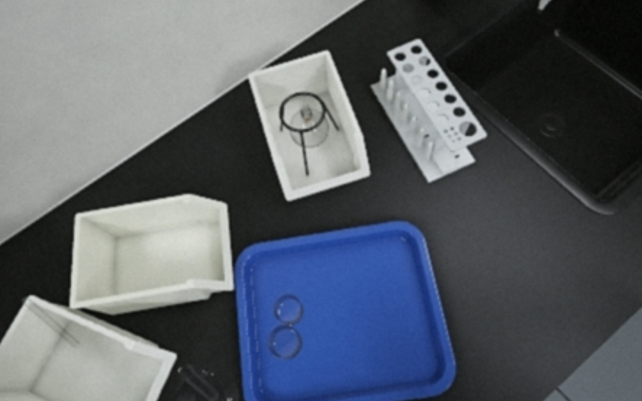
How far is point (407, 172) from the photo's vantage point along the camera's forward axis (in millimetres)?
858

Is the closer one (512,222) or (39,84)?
(39,84)

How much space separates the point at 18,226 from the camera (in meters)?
0.865

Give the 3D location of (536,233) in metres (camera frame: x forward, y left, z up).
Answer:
(0.798, -0.380, -0.058)

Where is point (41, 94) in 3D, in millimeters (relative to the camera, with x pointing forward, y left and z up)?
(686, 431, 163)

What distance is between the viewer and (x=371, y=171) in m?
0.864

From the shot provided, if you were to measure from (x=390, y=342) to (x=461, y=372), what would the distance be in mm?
119

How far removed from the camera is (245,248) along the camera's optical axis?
0.827 metres

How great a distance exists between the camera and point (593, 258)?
0.776m

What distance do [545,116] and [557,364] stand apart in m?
0.689

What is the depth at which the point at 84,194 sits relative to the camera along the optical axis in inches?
35.10

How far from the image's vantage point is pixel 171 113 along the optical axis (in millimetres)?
902

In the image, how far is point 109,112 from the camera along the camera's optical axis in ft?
2.615

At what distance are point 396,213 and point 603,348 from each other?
1033 mm

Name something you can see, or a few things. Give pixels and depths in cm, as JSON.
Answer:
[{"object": "white bin", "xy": [36, 395], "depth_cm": 75.5}, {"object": "small clear beaker", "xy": [286, 304], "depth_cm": 77.8}, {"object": "blue tray", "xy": [357, 340], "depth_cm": 75.2}, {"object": "white test tube rack", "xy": [442, 146], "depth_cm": 85.2}, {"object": "small clear container", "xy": [280, 338], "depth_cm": 75.9}]

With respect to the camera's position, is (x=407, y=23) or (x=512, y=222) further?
(x=407, y=23)

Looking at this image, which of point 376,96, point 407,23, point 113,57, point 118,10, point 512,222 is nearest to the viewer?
point 118,10

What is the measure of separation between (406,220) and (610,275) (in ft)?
1.140
